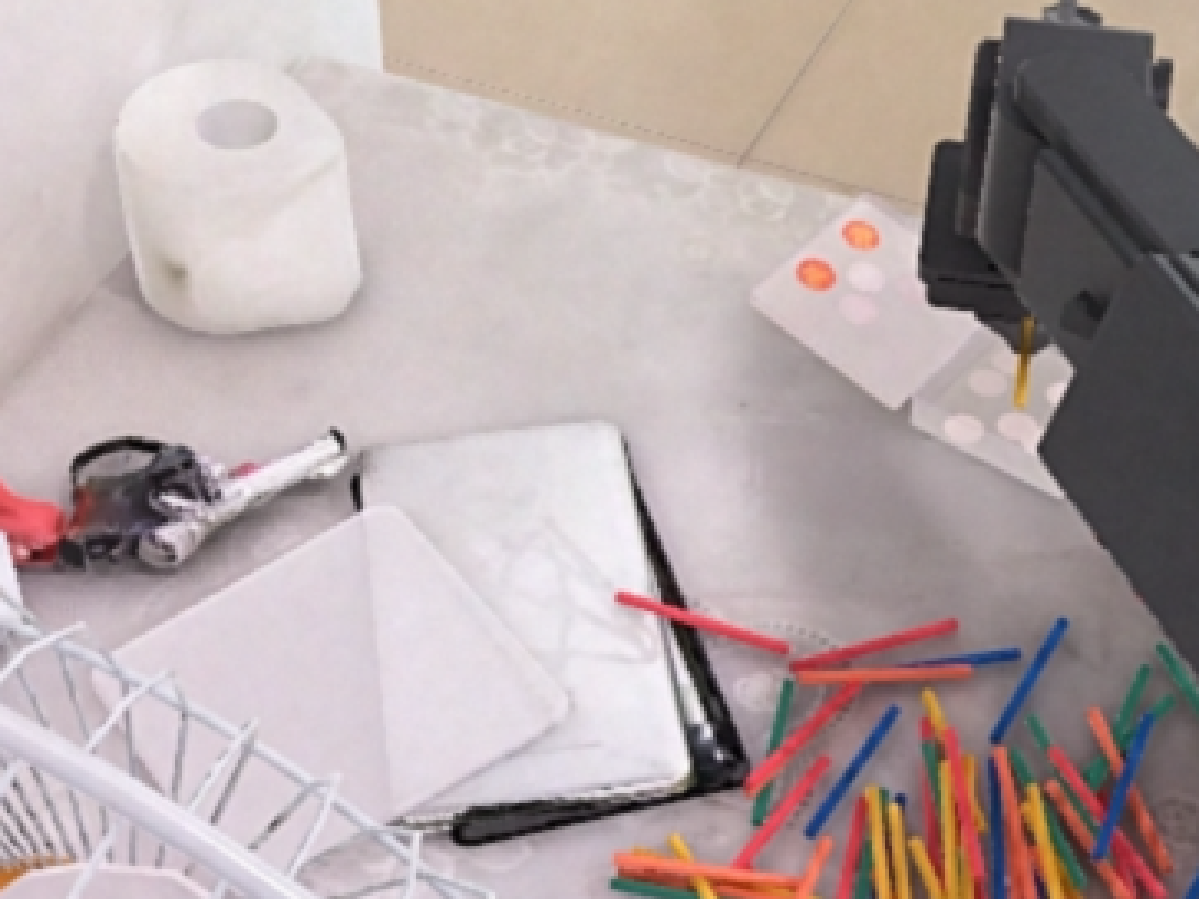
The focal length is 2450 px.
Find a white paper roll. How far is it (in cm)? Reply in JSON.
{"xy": [239, 156], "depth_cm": 109.4}
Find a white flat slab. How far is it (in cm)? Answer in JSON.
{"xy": [500, 520], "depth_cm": 104.7}
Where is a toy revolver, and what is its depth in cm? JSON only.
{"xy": [173, 520], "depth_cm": 102.6}
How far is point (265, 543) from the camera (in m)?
1.050
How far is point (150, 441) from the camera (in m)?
1.068
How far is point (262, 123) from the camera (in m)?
1.133
